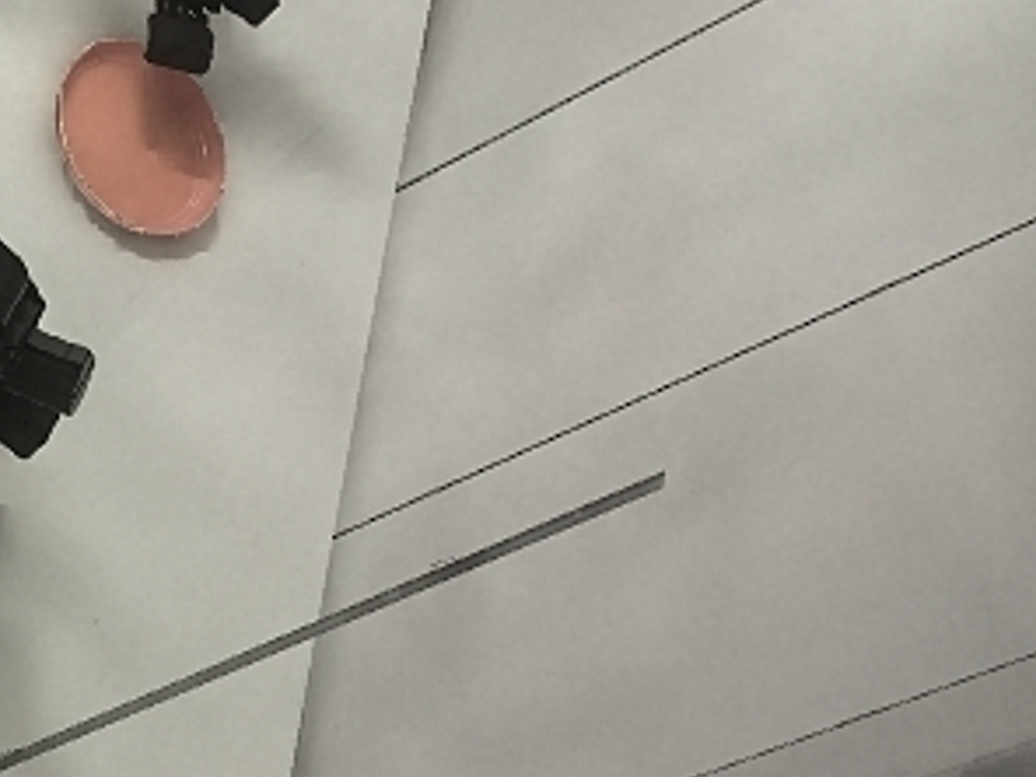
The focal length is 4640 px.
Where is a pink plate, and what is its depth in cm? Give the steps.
Pixel: (120, 166)
Edge pixels: (93, 45), (186, 230)
Size in pixels = √((186 - 93)² + (230 - 45)²) = 207 px
Real size ≈ 19.7 cm
Depth = focal length · real size / size in pixels = 4640 · 19.7 / 207 = 441.6 cm
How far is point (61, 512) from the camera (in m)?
4.230
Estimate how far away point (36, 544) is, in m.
4.199
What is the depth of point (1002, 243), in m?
3.816
